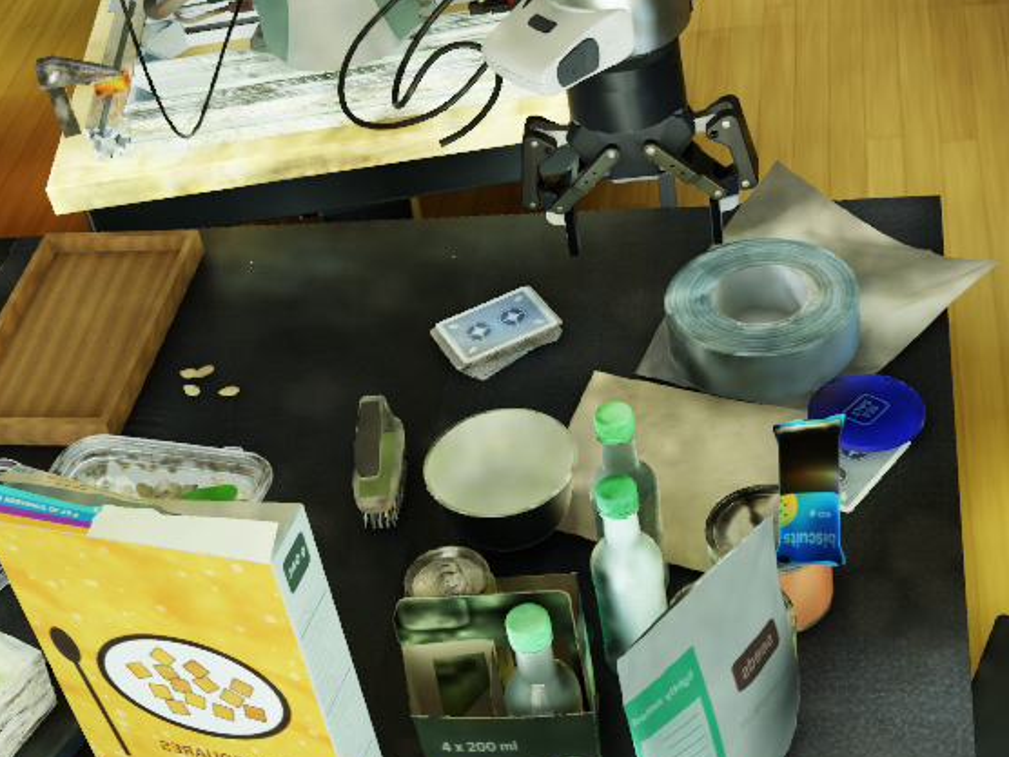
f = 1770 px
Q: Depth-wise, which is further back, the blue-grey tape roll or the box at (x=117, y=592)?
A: blue-grey tape roll
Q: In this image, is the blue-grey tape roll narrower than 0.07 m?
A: No
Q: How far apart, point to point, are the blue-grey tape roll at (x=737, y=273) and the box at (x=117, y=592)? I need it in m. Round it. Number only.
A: 0.6
